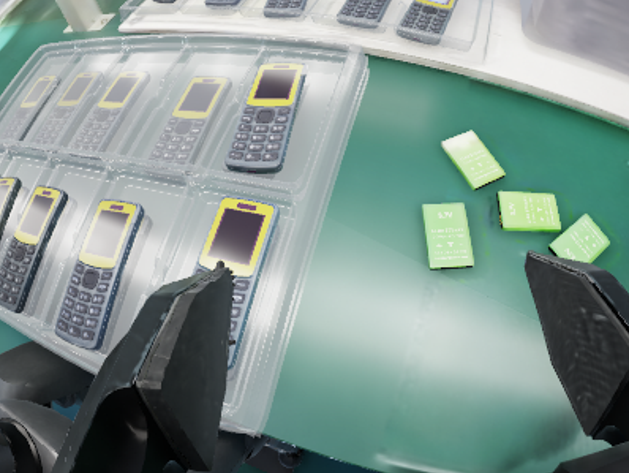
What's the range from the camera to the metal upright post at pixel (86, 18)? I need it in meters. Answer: The distance from the camera to the metal upright post at pixel (86, 18) is 0.479 m.
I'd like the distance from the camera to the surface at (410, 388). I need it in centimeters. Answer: The surface at (410, 388) has a depth from the camera of 24.6 cm.
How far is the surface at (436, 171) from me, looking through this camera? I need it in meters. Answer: From where the picture was taken, the surface at (436, 171) is about 0.313 m away.
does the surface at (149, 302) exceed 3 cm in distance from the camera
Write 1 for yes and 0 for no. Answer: 1
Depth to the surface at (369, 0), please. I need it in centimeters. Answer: Along the camera's viewing axis, the surface at (369, 0) is 38.7 cm out.
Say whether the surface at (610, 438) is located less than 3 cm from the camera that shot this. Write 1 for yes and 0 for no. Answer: 0
